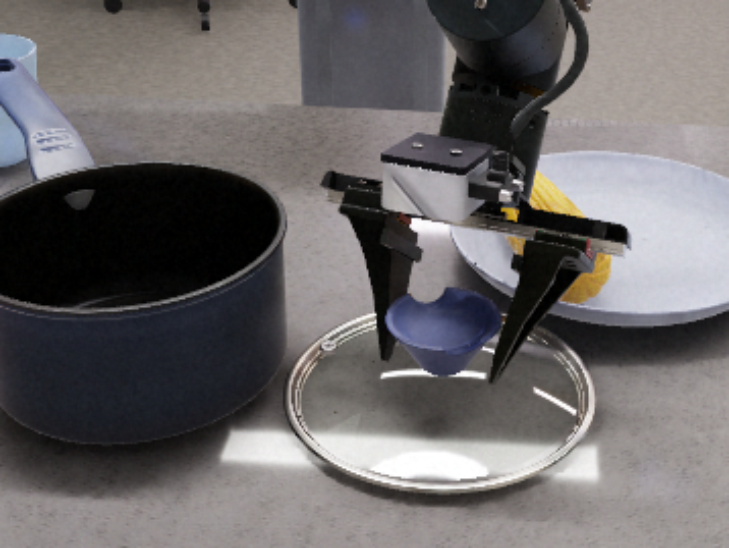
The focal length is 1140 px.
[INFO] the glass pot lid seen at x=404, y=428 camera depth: 0.587 meters
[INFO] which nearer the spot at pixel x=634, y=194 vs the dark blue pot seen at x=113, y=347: the dark blue pot seen at x=113, y=347
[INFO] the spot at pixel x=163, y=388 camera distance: 0.590 meters
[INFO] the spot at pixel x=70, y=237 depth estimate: 0.706 meters
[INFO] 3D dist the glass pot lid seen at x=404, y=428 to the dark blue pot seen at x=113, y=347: 0.148 meters
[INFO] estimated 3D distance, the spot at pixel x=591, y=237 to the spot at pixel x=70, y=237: 0.314 meters
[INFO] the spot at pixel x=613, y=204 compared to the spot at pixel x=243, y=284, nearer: the spot at pixel x=243, y=284
